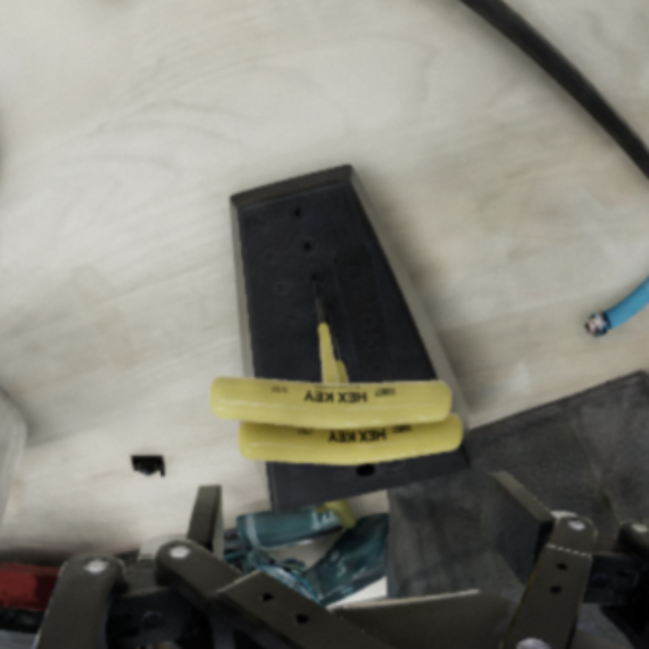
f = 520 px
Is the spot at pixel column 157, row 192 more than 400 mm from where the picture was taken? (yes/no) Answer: no
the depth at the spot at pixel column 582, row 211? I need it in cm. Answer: ~25.4 cm
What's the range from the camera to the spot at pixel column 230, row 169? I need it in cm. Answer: ~22.0 cm
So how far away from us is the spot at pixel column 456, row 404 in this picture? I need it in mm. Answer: ~306 mm
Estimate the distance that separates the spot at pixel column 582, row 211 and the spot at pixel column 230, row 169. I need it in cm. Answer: ~18.4 cm
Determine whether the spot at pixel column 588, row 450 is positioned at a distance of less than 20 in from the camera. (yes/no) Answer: yes
